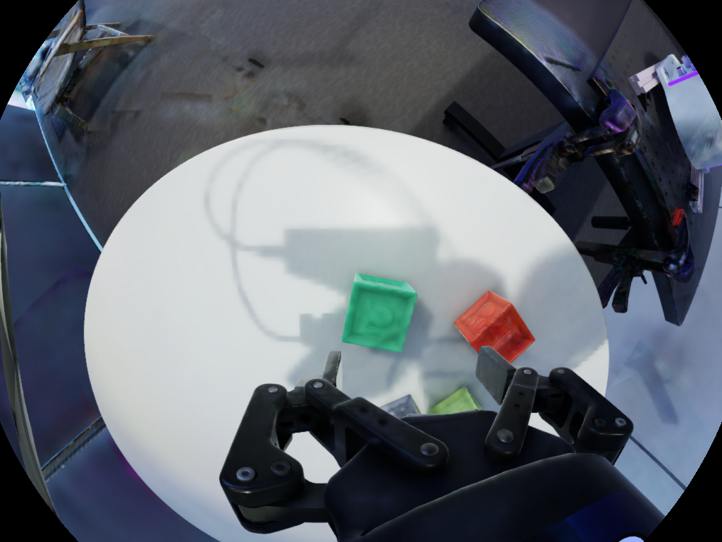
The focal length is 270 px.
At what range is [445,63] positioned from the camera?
2.897ft

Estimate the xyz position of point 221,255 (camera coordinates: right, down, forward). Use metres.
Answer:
(-0.152, -0.017, 0.267)

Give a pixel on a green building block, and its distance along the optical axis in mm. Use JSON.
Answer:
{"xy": [365, 322], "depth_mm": 224}

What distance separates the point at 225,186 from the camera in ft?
0.839

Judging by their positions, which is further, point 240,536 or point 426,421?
point 240,536

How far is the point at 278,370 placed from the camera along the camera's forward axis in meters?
0.286

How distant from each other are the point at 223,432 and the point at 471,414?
37.1 cm

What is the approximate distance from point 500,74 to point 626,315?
50.77 inches

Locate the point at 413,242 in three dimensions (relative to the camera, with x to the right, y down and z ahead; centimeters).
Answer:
(5.2, -2.8, 26.2)

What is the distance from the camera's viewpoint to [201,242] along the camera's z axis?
26.5cm

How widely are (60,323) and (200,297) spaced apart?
103.7 centimetres

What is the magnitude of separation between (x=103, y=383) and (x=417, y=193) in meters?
0.609

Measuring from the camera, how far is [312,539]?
13.96 inches

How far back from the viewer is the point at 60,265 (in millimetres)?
698

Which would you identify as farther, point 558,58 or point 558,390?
point 558,58

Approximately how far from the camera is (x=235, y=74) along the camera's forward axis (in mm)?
896

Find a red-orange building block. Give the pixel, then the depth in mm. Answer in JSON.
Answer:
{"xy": [484, 327], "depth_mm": 221}

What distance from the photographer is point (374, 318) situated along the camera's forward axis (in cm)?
22.2

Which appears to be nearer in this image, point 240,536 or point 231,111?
point 240,536
